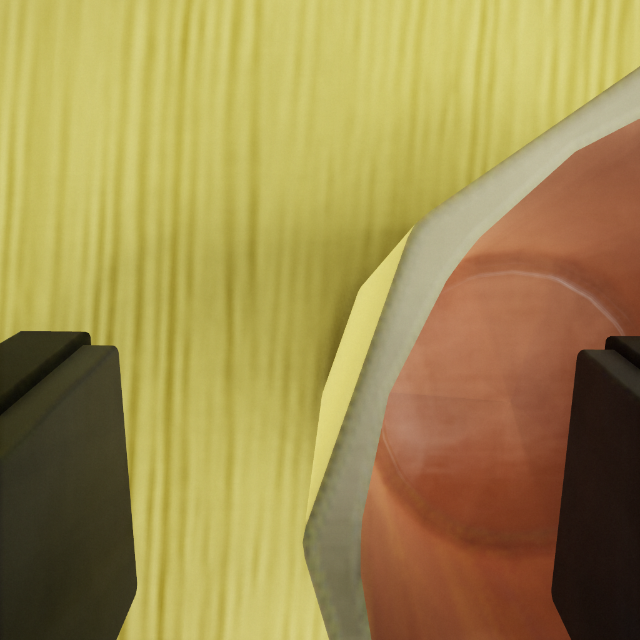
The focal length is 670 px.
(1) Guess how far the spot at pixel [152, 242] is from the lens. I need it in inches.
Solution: 6.0 inches
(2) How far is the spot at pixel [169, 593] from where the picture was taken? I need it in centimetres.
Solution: 15.1 centimetres
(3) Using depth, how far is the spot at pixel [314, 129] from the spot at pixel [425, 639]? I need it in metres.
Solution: 0.107 metres
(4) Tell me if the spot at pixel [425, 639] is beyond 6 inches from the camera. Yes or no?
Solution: no
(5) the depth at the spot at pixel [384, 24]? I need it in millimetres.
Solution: 151 millimetres
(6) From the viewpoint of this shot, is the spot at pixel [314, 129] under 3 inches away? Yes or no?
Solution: no
